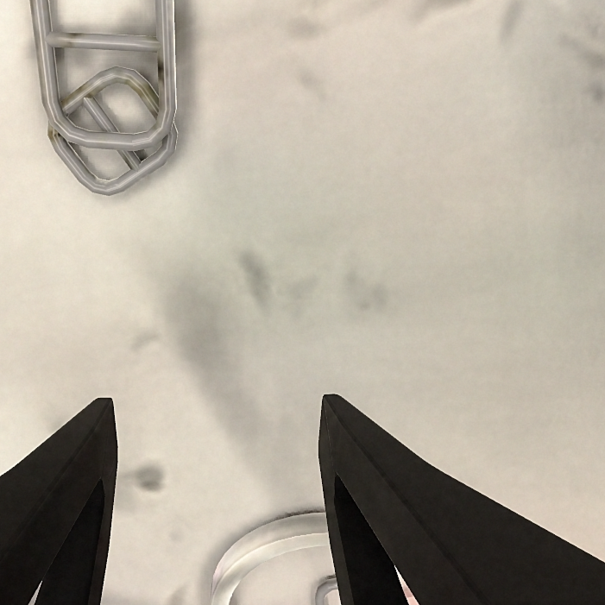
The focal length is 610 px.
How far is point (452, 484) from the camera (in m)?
0.07
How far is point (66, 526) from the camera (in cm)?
8.0
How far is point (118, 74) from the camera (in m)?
0.11
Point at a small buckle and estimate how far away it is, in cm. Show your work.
Pixel: (49, 82)
Edges: (35, 47), (175, 44)
Span in the image = sqrt((175 - 35)^2 + (47 - 44)^2) = 140 px
True span: about 2.4 cm
Depth = focal length * true span / span in the image = 610 * 2.4 / 140 = 10.5 cm
